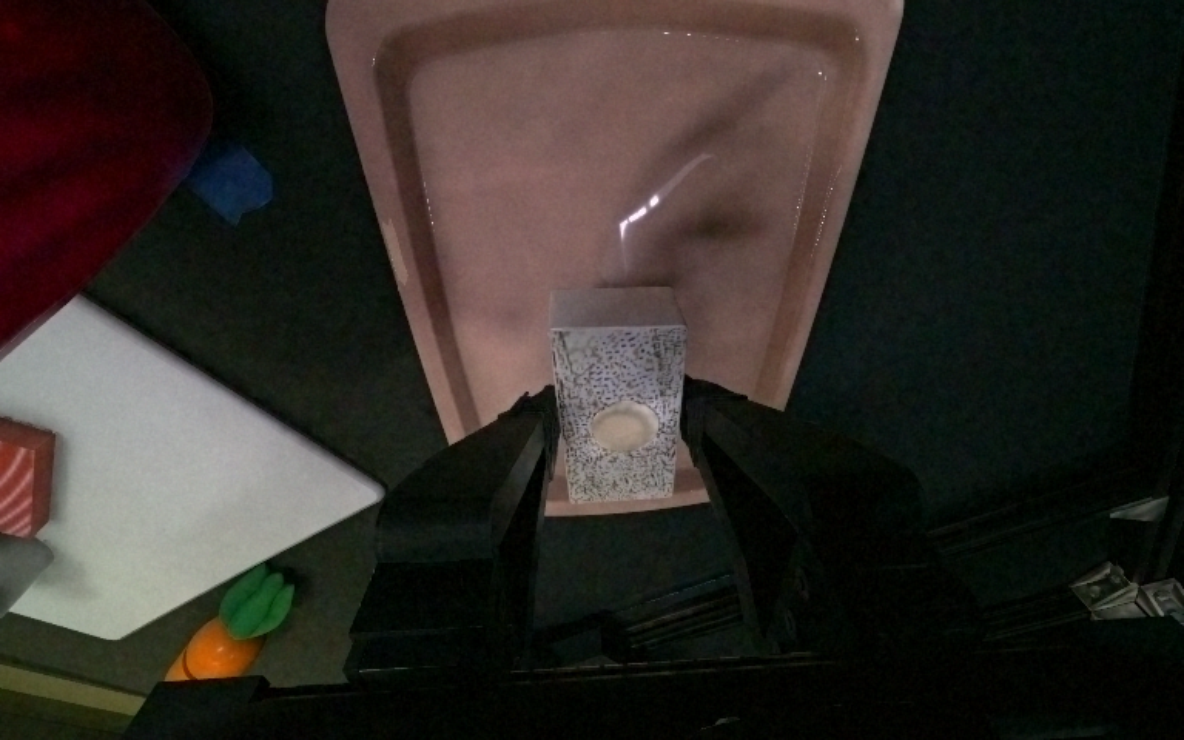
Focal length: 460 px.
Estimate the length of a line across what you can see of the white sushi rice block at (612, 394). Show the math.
True size ≈ 3.6 cm
Edges: (556, 396), (682, 393)
Size in the image = √((682 − 556)² + (396 − 393)²) = 126 px
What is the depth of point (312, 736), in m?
0.060
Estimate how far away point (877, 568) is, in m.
0.071
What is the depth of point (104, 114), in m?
0.093
